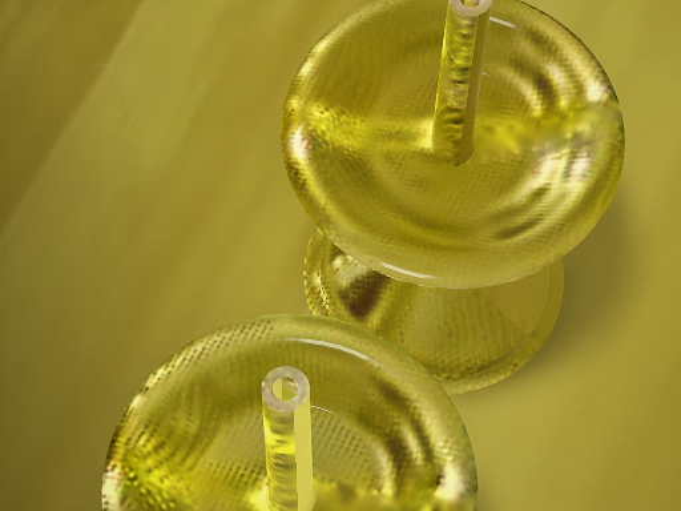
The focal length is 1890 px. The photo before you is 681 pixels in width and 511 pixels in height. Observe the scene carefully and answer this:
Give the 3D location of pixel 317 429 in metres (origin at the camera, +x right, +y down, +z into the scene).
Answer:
(-0.005, 0.035, 0.381)

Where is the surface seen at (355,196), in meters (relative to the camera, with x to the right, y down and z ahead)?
(0.003, -0.013, 0.400)

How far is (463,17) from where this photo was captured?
0.36 meters

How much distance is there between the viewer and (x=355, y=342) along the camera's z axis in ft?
1.25

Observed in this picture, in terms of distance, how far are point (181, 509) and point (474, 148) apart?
10.2 cm

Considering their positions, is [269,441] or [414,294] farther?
[414,294]

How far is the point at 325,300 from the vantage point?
0.46 metres

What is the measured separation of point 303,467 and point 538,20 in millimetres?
122

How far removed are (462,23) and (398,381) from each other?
7.3 centimetres

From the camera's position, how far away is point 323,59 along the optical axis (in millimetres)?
409

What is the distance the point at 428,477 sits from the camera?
371mm

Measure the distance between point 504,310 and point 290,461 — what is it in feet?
0.41

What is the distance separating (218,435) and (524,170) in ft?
0.29

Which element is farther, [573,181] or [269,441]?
[573,181]

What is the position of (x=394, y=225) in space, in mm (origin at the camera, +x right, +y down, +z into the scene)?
(11, -6, 398)

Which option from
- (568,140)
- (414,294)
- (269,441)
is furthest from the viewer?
(414,294)

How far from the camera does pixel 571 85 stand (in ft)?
1.34

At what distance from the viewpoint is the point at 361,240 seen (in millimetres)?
391

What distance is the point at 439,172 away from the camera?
407 millimetres

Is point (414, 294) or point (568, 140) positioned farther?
point (414, 294)

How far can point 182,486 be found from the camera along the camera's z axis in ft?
1.23

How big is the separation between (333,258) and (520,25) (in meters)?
0.08

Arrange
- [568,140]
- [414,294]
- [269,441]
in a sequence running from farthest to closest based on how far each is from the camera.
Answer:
[414,294] → [568,140] → [269,441]
